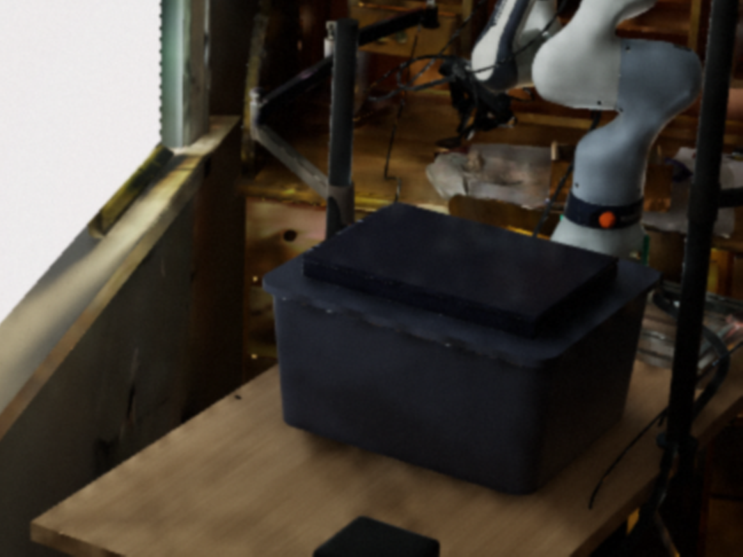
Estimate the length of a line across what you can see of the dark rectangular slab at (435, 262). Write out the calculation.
Actual size ≈ 36.8 cm
Edge pixels: (334, 237), (586, 301)
Apparent size = √((586 - 334)² + (301 - 237)²) = 260 px
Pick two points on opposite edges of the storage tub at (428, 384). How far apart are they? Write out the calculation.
Actual size ≈ 51.1 cm
Edge pixels: (275, 311), (627, 391)
Apparent size = √((627 - 275)² + (391 - 311)²) = 361 px
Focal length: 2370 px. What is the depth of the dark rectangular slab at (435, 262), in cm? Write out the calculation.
Distance from the camera = focal length · actual size / apparent size = 2370 · 36.8 / 260 = 335.4 cm
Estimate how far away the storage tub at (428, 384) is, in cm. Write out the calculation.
Distance from the camera = focal length · actual size / apparent size = 2370 · 51.1 / 361 = 335.5 cm
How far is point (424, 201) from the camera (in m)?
4.150
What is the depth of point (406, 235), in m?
3.342
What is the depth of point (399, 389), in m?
3.196
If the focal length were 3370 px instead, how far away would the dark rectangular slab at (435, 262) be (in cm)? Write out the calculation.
Distance from the camera = focal length · actual size / apparent size = 3370 · 36.8 / 260 = 477.0 cm
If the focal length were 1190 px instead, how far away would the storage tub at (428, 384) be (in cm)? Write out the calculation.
Distance from the camera = focal length · actual size / apparent size = 1190 · 51.1 / 361 = 168.4 cm
